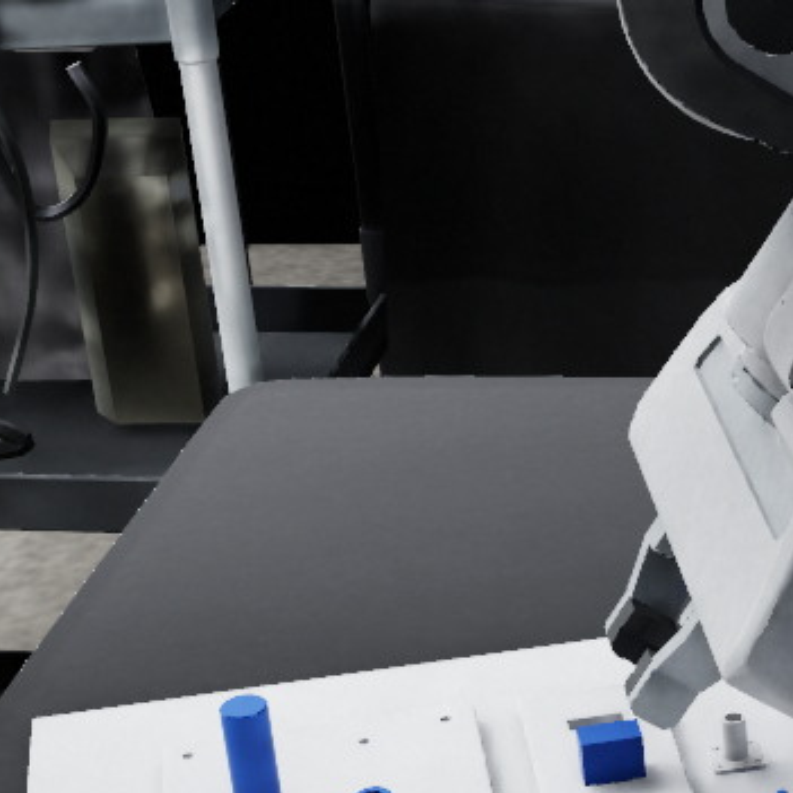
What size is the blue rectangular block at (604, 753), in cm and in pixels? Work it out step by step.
Real size ~ 2.2 cm
Opposite edges: (578, 757), (643, 748)
Size in the image = sqrt((643 - 578)**2 + (757 - 748)**2) = 66 px
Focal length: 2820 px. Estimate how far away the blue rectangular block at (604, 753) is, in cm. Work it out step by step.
Distance = focal length * real size / size in the image = 2820 * 2.2 / 66 = 94.0 cm
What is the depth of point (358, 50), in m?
2.210
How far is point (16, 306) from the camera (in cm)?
224.3
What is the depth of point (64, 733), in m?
1.018
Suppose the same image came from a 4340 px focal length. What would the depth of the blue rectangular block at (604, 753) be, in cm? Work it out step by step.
Distance = focal length * real size / size in the image = 4340 * 2.2 / 66 = 144.7 cm
